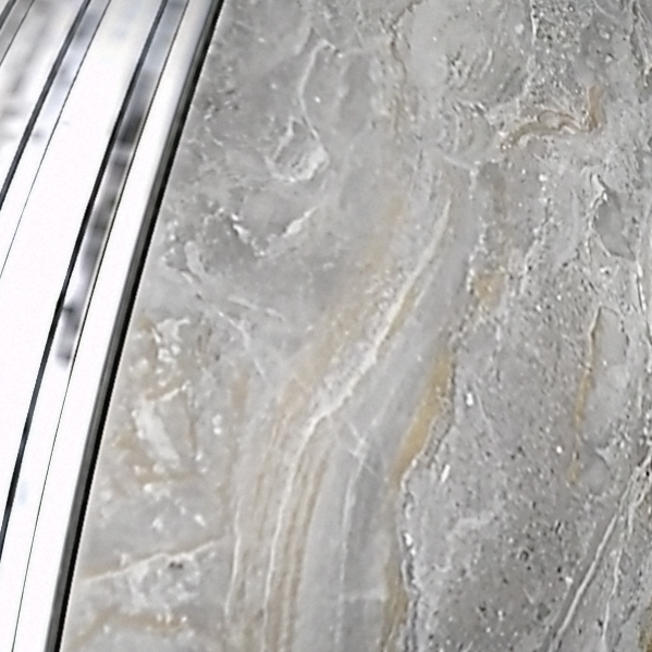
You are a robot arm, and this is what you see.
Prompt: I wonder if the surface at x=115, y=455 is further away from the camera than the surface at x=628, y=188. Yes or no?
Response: No

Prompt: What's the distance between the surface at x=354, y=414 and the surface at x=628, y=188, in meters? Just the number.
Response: 0.156

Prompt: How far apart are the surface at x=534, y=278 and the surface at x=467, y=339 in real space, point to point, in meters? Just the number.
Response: 0.038

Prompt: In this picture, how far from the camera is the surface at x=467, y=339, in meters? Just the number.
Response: 0.229

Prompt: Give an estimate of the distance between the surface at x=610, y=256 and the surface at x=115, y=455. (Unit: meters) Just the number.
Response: 0.193

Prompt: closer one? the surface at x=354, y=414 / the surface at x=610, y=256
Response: surface at x=354, y=414

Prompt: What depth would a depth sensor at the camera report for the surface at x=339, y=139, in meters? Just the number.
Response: 0.244

